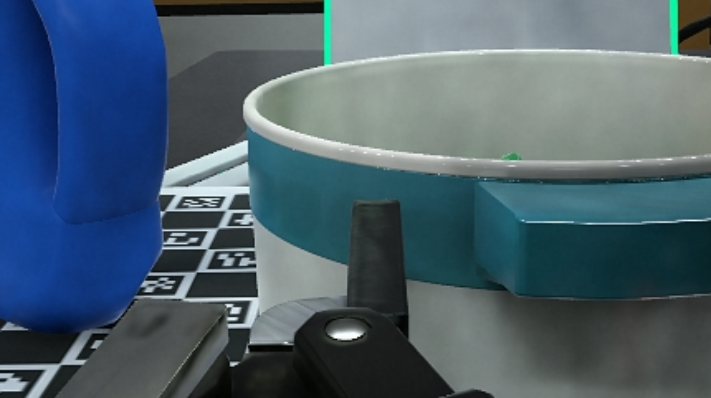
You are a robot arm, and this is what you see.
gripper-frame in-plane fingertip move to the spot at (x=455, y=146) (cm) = 0.8 to the left; 2.8 down
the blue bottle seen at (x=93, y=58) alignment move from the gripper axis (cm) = 9.1 to the left; 0.9 up
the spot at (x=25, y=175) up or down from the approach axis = down
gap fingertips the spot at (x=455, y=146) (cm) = 12.1
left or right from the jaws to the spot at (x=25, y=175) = left
